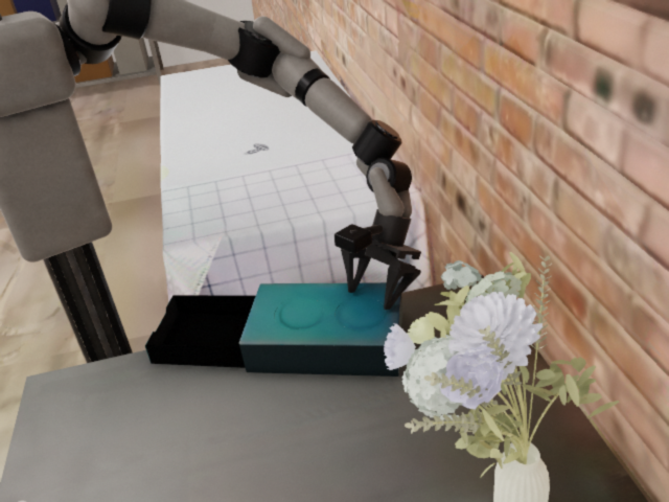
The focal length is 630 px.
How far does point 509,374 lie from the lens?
60.6 centimetres

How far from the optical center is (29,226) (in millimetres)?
1128

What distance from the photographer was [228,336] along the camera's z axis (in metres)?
1.09

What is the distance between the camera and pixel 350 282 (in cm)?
104.0

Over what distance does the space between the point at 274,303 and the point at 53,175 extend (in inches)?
17.85

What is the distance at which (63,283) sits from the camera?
4.373 feet

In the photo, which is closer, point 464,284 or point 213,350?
point 464,284

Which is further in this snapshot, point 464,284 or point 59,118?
point 59,118

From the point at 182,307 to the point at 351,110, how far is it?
46.5 cm

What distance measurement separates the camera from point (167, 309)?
1.11 meters

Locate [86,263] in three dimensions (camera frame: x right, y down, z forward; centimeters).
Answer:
(-53.1, 2.6, 135.7)

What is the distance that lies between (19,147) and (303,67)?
19.47 inches

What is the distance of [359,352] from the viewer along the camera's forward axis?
3.159 feet

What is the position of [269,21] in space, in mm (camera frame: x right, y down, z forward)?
(-110, -386, 1068)

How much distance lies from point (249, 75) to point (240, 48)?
58 mm

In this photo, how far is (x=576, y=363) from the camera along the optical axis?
65.2 centimetres
